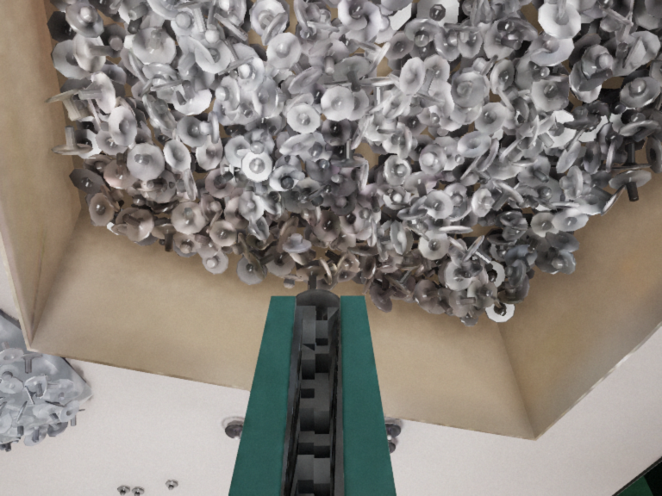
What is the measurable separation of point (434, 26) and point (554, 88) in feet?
0.113

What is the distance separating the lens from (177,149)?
131 mm

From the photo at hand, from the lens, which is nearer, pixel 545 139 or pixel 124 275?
pixel 545 139

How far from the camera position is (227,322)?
152mm

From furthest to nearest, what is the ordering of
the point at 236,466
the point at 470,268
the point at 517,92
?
the point at 470,268, the point at 517,92, the point at 236,466

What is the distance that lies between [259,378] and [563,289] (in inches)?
4.72

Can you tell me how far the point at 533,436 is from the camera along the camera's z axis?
6.18 inches

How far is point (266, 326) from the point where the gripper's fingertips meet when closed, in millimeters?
16

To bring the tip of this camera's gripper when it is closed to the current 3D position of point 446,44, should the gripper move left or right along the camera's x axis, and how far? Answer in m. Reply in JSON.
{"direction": "right", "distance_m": 0.029}

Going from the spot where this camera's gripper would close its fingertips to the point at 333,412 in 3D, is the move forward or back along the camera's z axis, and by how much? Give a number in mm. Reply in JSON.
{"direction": "back", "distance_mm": 24}

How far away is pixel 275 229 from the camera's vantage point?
0.157 m

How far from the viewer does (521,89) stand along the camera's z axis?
125mm

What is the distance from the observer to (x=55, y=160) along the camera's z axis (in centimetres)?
13.9

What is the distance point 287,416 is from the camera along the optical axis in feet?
0.224

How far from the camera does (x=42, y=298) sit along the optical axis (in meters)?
0.135

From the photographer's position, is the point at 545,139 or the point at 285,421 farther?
the point at 545,139

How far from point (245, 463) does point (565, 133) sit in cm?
11.1

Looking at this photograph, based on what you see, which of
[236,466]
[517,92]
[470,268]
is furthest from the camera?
[470,268]

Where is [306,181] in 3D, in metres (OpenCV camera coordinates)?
(-0.007, -0.019, 0.143)

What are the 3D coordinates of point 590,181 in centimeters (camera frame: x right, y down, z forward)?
(6.8, -1.8, 13.6)

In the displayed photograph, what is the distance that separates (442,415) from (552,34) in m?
0.105

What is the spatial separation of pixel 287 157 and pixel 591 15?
0.078 m

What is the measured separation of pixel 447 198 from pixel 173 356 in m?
0.085

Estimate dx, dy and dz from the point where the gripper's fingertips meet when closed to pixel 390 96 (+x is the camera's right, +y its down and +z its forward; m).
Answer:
(0.016, -0.054, 0.031)

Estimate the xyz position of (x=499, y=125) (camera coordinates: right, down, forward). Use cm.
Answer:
(4.0, -2.9, 12.3)

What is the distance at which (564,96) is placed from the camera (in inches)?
4.89

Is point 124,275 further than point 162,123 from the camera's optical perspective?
Yes
